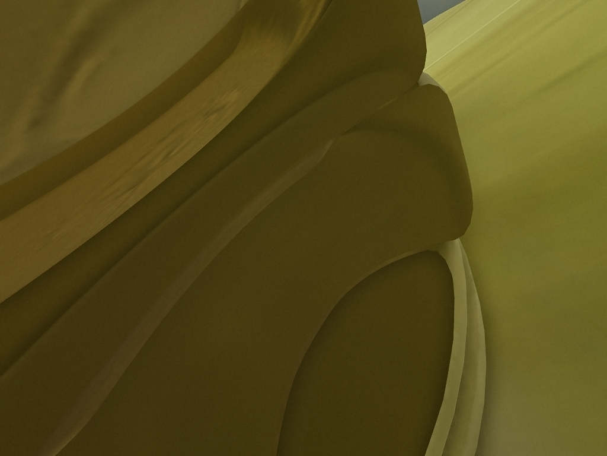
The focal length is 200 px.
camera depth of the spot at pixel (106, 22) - 2 cm
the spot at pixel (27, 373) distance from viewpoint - 2 cm
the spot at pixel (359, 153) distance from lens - 3 cm
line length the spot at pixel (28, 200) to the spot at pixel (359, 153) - 4 cm
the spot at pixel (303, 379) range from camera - 2 cm
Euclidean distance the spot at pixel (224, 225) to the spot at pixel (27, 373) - 3 cm
